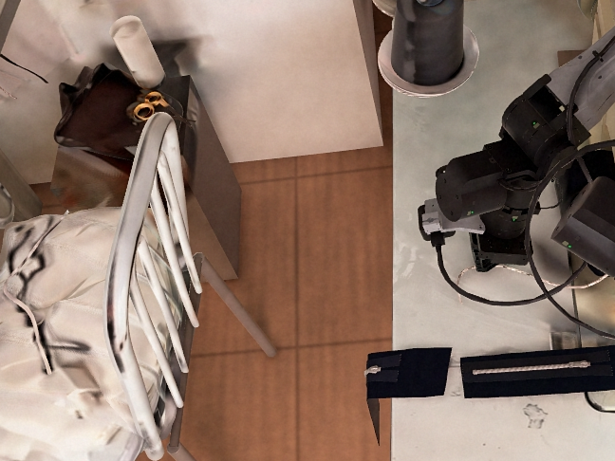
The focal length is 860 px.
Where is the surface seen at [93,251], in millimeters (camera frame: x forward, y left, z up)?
(1571, 393, -39)

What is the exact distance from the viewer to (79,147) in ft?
6.14

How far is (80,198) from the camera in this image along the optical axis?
6.196 feet

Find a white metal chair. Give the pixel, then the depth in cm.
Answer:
[146,159], 117.9 cm

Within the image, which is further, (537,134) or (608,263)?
(537,134)

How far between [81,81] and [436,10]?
116.3 centimetres

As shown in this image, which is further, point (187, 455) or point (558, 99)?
point (187, 455)

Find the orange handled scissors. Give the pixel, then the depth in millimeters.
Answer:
(158, 101), 1846 millimeters

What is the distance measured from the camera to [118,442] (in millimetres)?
1406

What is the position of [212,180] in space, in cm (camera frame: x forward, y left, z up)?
(204.5, 22.8, 11.9)

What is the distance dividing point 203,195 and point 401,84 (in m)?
0.92

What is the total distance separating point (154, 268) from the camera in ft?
4.11

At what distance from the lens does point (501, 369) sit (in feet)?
3.44

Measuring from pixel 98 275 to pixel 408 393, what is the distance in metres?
0.72

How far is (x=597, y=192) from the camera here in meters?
0.68

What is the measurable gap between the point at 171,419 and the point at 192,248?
62.9cm

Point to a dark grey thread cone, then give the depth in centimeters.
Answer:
(422, 23), 99.7 centimeters

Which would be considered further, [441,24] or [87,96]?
[87,96]

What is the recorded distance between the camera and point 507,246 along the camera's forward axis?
1.03 metres

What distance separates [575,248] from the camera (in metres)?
0.70

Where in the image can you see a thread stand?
(395, 81)

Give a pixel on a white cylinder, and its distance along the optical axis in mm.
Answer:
(126, 38), 1753 mm
